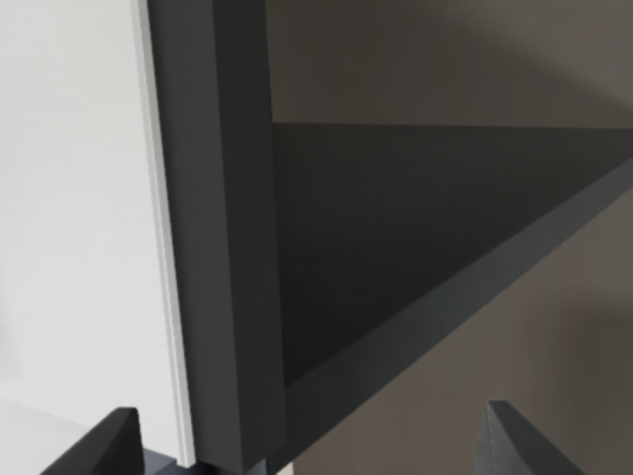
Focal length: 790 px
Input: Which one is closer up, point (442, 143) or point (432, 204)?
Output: Point (432, 204) is the nearer one.
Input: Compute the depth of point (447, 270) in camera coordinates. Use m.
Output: Roughly 0.368 m.
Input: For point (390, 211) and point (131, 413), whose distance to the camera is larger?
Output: Point (390, 211) is the farther one.
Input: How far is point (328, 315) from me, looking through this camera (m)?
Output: It's 0.316 m away.
